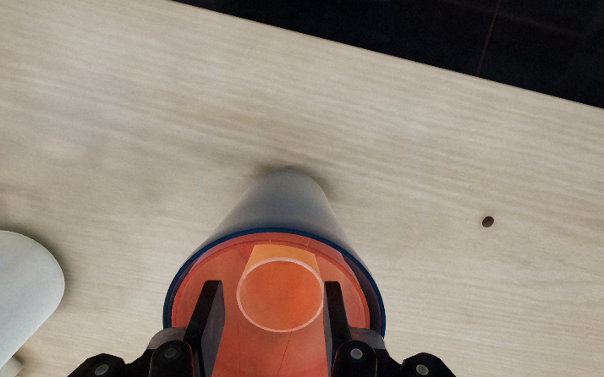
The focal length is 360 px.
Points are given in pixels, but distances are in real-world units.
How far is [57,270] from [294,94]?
0.206 meters

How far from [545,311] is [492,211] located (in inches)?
3.91

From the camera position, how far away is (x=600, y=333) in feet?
0.947

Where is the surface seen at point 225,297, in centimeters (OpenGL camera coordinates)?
(-3.9, -5.5, -18.4)

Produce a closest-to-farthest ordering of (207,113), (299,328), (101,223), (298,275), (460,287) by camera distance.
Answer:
(299,328) → (298,275) → (207,113) → (101,223) → (460,287)

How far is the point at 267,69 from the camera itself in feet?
0.725

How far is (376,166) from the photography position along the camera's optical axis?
0.242 metres

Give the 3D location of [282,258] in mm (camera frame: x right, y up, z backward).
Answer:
(-9, -31, -159)

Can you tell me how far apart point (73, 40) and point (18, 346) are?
19.0cm

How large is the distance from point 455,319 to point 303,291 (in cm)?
15.7

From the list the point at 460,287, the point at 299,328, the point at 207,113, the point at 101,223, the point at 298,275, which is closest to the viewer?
the point at 299,328

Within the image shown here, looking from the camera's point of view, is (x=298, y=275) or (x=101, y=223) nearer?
(x=298, y=275)

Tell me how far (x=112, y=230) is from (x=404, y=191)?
0.206 m

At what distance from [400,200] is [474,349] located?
14.6 centimetres

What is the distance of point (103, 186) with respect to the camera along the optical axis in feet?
0.802

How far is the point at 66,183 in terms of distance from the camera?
0.243 m

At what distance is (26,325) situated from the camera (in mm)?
223

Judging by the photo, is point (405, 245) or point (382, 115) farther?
point (405, 245)

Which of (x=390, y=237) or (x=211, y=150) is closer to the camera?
(x=211, y=150)

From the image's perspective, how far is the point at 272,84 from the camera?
224mm

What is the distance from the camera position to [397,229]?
0.258 m

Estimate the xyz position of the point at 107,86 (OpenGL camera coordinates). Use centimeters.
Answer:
(-12.0, 6.3, -22.3)

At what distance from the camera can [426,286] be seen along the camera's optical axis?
10.75 inches
